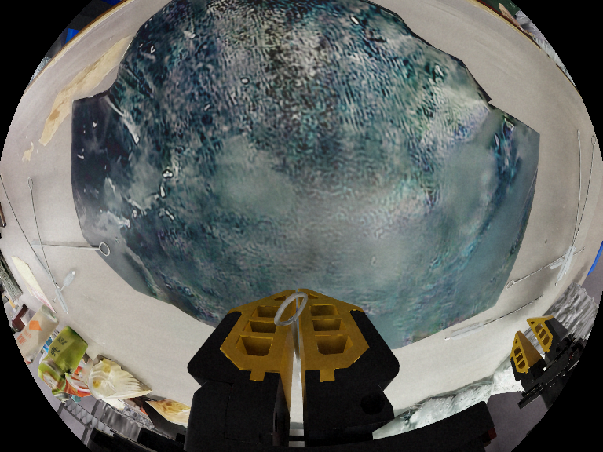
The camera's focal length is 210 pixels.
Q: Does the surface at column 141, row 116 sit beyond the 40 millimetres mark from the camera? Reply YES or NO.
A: YES
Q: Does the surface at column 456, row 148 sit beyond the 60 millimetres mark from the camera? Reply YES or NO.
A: YES
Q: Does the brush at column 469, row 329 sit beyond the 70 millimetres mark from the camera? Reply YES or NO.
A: YES
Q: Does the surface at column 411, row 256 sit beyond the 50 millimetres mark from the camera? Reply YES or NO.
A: YES
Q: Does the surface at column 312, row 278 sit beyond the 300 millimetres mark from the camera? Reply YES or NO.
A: NO
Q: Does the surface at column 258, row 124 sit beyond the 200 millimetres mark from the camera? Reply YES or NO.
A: NO
